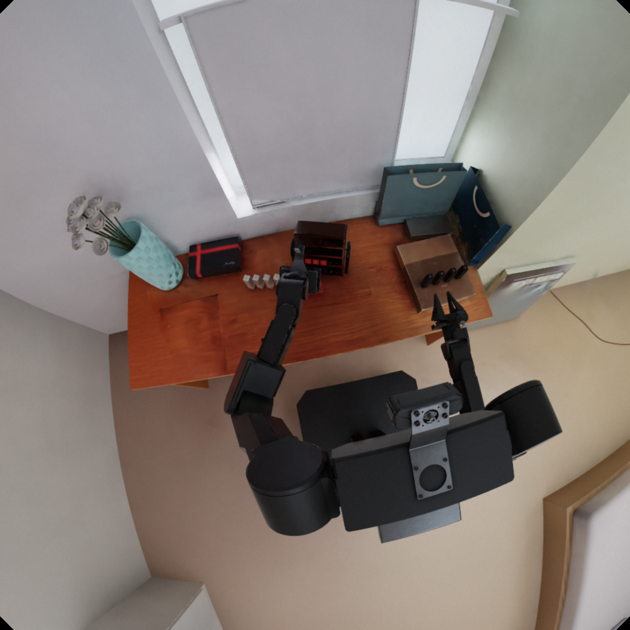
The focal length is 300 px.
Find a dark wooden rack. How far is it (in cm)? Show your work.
Position in the image: (318, 234)
Opposite edges: (291, 245), (350, 251)
Apparent size = √((350 − 291)² + (251 − 245)²) = 59 px
Actual size ≈ 19.3 cm
Depth = focal length × actual size / apparent size = 300 × 19.3 / 59 = 98.1 cm
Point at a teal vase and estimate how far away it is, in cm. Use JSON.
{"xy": [138, 242], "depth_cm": 80.0}
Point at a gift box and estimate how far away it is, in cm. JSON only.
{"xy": [208, 263], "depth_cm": 105.5}
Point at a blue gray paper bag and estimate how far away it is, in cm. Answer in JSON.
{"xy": [441, 182], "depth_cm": 88.5}
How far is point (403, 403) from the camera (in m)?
0.340
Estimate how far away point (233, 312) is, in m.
1.052
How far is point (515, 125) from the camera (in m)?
0.596
